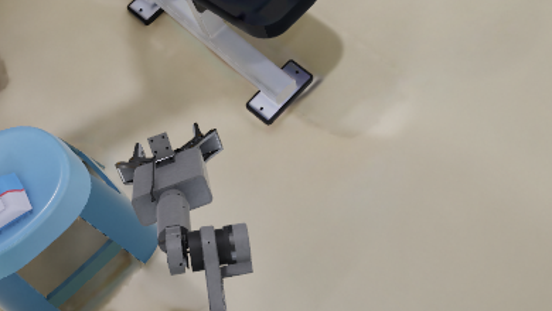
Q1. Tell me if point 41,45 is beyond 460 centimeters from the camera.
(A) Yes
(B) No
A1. (B) No

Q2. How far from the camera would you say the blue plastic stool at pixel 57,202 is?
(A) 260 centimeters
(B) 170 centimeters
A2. (B) 170 centimeters

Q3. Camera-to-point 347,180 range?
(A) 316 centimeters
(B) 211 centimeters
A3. (B) 211 centimeters

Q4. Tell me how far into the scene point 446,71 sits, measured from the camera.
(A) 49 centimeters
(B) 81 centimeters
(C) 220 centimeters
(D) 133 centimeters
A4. (C) 220 centimeters

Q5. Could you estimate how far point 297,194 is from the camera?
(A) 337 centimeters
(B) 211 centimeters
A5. (B) 211 centimeters

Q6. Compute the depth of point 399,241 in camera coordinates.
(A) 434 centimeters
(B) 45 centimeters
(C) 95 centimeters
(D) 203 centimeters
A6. (D) 203 centimeters

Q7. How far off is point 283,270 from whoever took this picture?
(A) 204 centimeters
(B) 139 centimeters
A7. (A) 204 centimeters

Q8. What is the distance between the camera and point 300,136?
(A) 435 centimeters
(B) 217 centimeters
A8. (B) 217 centimeters

